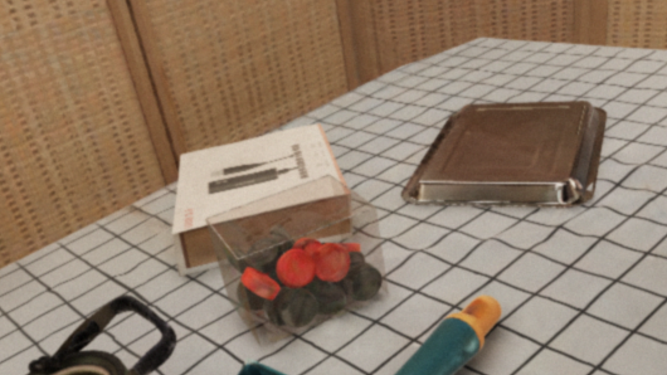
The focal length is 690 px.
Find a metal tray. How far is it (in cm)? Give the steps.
Pixel: (532, 164)
Edge pixels: (426, 151), (600, 155)
Size in the image = √((600 - 426)² + (155 - 151)²) = 174 px
Real size ≈ 18.0 cm
Distance = focal length × real size / size in the image = 690 × 18.0 / 174 = 71.4 cm
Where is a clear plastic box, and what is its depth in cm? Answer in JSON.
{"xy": [298, 235], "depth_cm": 49.7}
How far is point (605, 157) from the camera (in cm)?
68.5
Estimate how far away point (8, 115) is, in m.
0.974
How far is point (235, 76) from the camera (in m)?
1.260
